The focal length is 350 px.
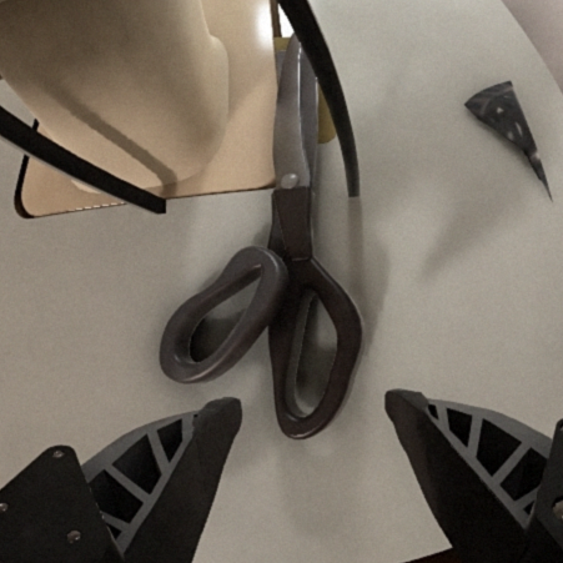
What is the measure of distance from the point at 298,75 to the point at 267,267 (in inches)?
4.82

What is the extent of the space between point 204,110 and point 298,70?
2.61 inches

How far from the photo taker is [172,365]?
14.2 cm

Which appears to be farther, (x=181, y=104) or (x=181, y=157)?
(x=181, y=157)

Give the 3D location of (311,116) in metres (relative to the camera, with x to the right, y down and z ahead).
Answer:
(0.015, -0.088, 0.172)

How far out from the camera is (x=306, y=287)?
14.6 cm

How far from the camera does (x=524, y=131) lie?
17.2cm

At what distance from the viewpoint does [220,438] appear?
9.4 centimetres

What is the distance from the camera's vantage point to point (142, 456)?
74mm

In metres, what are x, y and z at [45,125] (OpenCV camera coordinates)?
(-0.113, -0.068, 0.125)

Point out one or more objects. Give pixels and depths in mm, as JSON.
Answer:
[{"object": "scissors", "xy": [292, 210], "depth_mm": 154}]

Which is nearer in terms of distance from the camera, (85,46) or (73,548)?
(73,548)

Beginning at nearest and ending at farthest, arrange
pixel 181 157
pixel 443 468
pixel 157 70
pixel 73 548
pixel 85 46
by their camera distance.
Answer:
pixel 73 548 → pixel 443 468 → pixel 85 46 → pixel 157 70 → pixel 181 157

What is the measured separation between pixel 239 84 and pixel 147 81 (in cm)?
9.4

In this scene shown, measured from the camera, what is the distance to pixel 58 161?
11.3 cm

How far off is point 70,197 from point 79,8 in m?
0.13

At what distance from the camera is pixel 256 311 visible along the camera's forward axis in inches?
5.36

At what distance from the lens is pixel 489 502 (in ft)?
0.15
